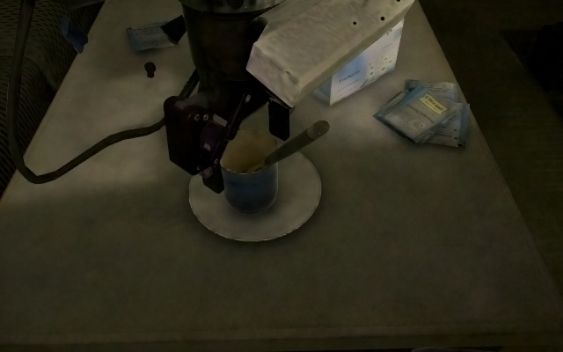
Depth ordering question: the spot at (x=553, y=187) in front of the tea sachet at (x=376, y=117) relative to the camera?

nope

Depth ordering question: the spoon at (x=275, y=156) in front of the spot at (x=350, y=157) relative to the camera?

yep

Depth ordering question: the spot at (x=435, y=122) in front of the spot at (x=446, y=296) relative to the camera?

nope

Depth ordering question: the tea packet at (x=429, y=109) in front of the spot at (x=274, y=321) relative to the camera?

nope

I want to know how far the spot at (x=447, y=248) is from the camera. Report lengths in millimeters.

around 439 millimeters

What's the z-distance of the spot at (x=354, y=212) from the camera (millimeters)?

around 470 millimeters

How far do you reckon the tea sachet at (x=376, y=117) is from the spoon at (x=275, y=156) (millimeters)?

around 227 millimeters

